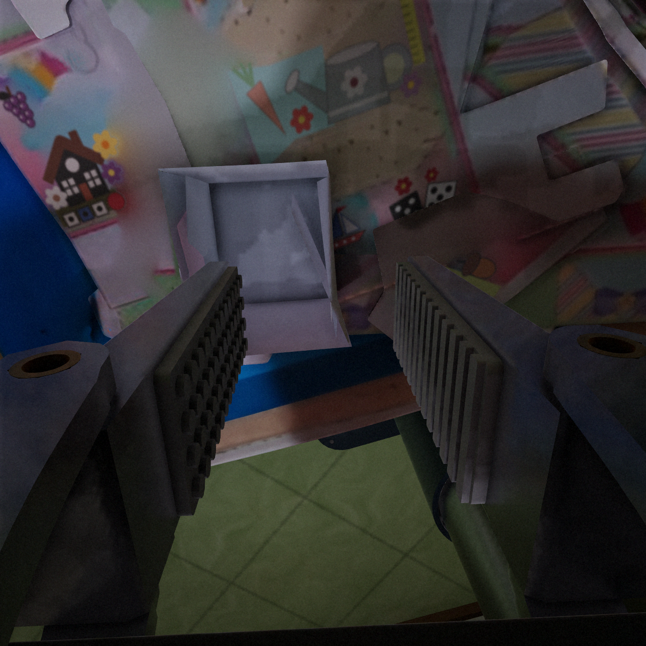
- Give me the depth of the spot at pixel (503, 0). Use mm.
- about 160 mm
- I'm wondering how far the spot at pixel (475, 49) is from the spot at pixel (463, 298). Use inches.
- about 5.3 in
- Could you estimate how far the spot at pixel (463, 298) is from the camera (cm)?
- about 7.3 cm
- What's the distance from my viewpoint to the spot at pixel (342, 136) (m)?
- about 0.171 m
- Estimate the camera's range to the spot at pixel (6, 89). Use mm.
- about 162 mm
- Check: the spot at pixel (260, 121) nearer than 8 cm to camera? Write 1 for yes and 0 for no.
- 0
